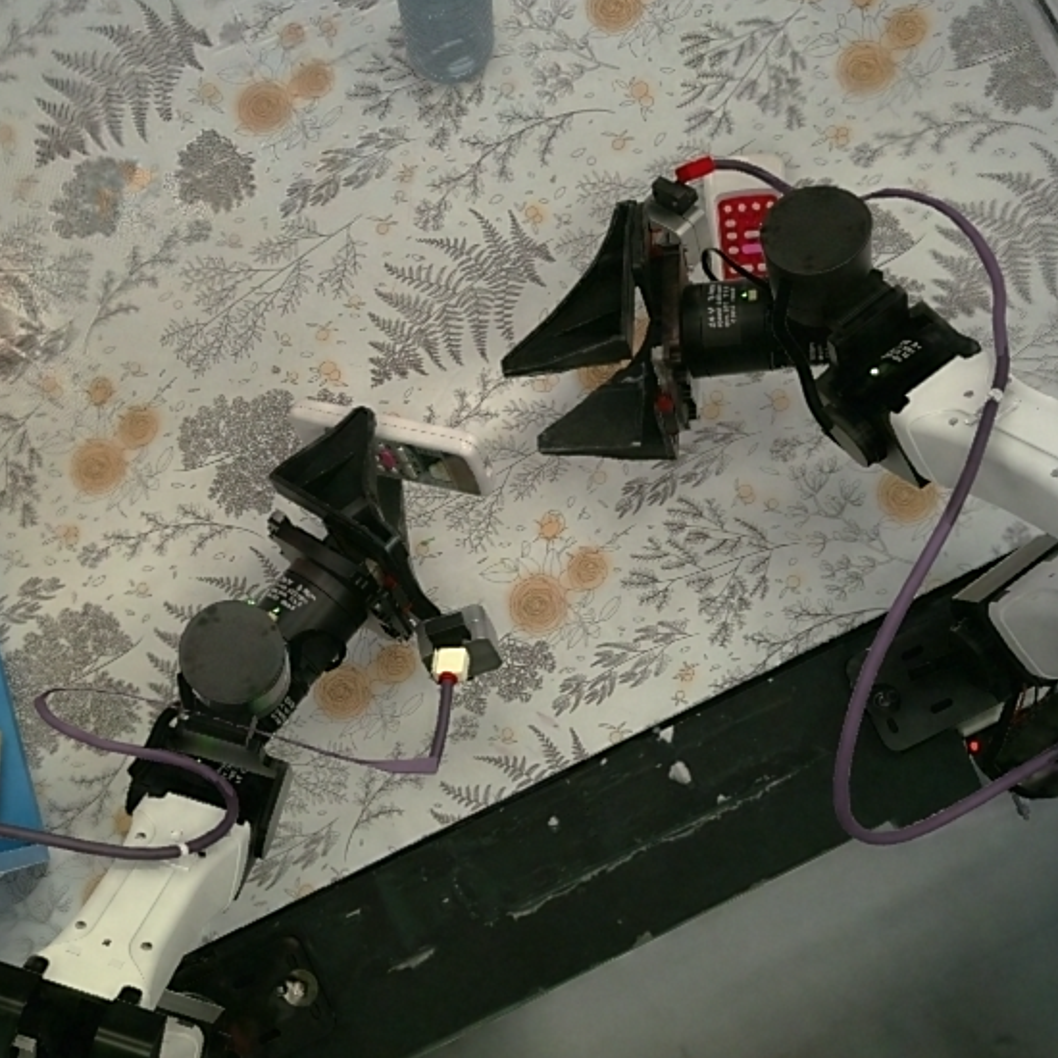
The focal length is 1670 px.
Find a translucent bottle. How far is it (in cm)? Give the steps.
Pixel: (433, 29)
Opposite edges: (402, 25), (492, 20)
Apparent size = sqrt((492 - 402)**2 + (25 - 20)**2) = 90 px
Physical size ~ 6.1 cm
Depth = focal length * physical size / apparent size = 1670 * 6.1 / 90 = 113.2 cm
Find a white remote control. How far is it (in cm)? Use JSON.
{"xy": [416, 458], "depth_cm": 103.1}
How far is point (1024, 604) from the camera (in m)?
0.930
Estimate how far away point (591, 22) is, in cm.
119.8
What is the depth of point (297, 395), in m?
1.183
